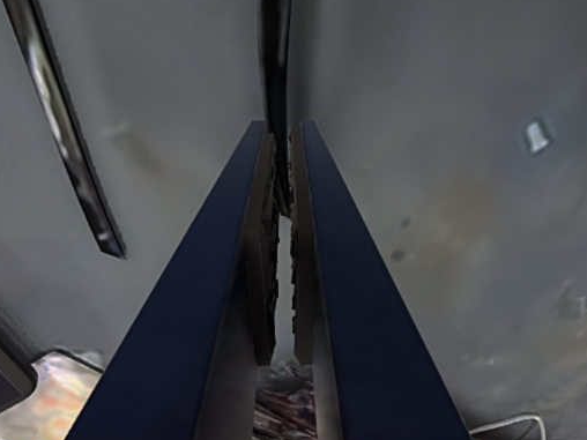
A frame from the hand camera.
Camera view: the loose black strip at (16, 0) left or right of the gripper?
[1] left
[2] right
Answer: [1] left
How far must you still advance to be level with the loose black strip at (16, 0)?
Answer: 0.017 m.
